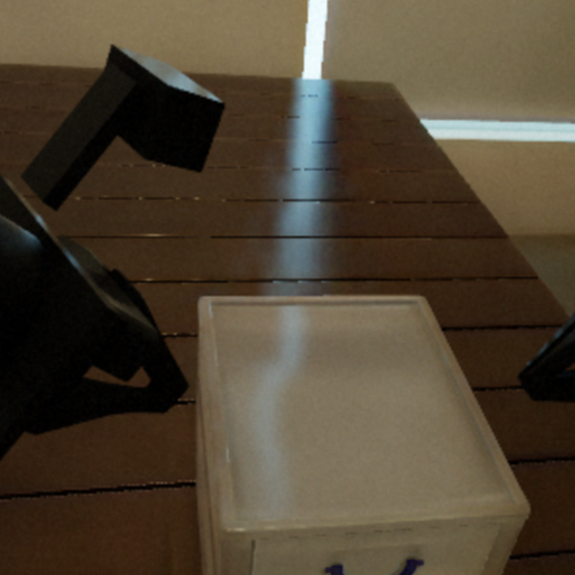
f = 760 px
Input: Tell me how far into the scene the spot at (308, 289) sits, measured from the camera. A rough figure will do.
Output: 29 inches
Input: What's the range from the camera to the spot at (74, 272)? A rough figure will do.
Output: 10 inches
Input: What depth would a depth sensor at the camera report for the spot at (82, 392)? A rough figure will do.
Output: 12 inches
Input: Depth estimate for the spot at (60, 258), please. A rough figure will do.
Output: 10 inches
